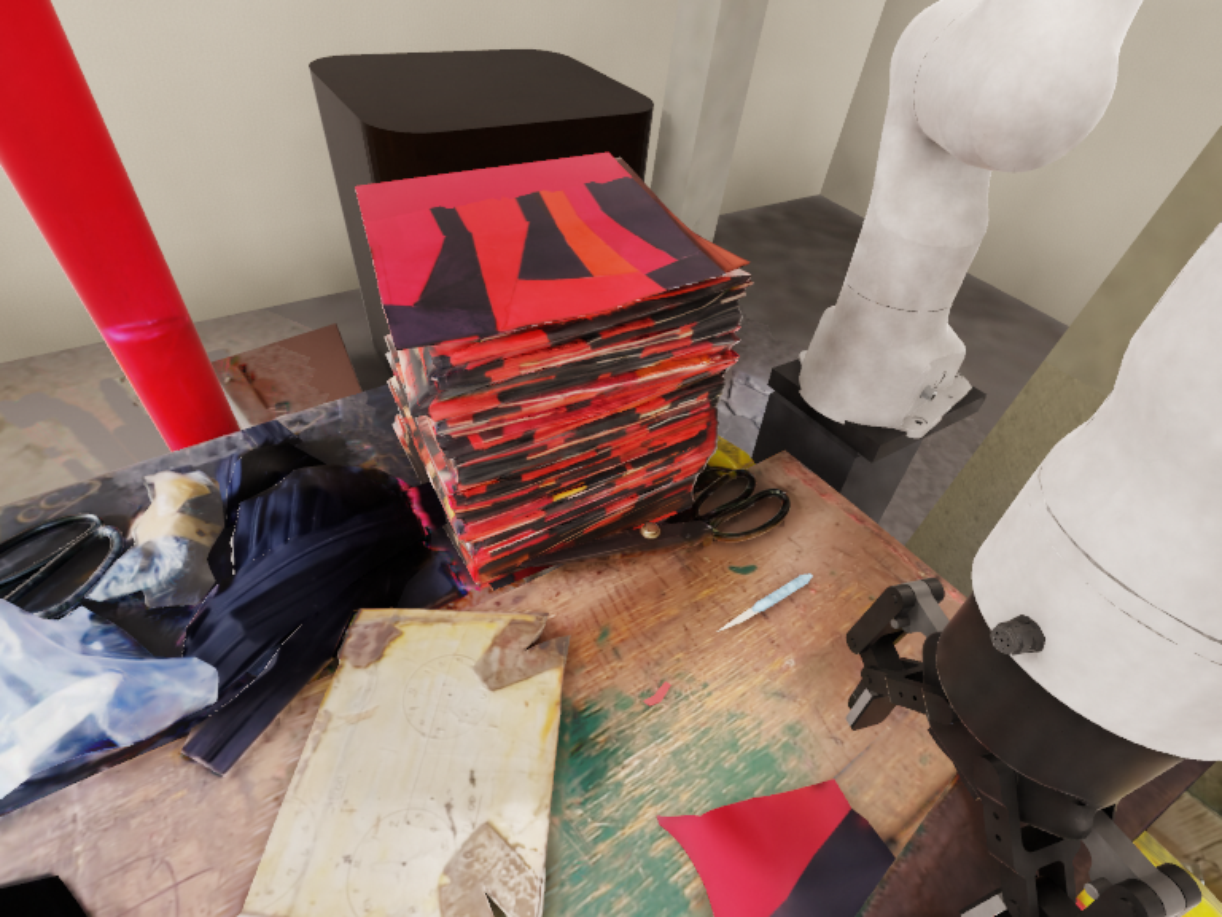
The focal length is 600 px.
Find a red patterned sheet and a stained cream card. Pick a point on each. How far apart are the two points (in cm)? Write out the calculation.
Red patterned sheet: pixel (575, 223), depth: about 48.3 cm
Stained cream card: pixel (457, 729), depth: about 41.7 cm
Difference in the image plane: about 38.8 cm
Depth difference = 48.3 - 41.7 = 6.6 cm
Distance = sqrt(difference in the image plane^2 + depth difference^2) = sqrt(38.8^2 + 6.6^2) = 39.4 cm
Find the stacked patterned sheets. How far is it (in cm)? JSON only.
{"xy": [560, 503], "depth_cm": 49.3}
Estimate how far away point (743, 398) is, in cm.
208.2
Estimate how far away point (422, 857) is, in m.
0.362
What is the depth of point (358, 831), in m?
0.367
